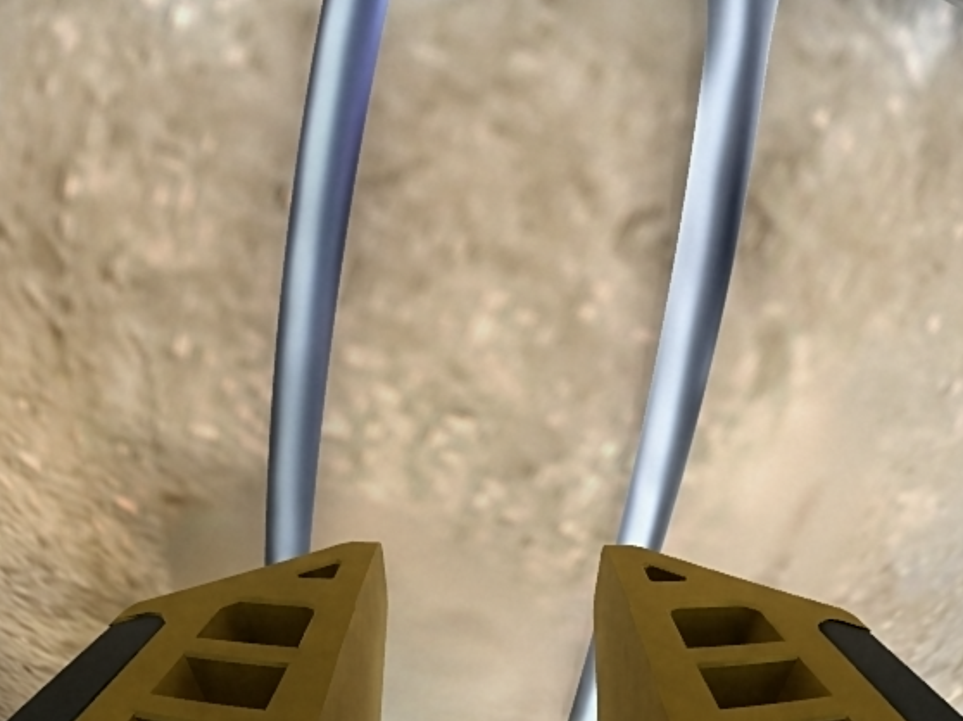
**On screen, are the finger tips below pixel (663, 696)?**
No.

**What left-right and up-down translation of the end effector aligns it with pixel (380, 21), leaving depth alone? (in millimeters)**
Left by 19 millimetres, then up by 70 millimetres.

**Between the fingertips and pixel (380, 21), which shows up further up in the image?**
Pixel (380, 21).

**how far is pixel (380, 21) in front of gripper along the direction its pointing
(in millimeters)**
51 millimetres.

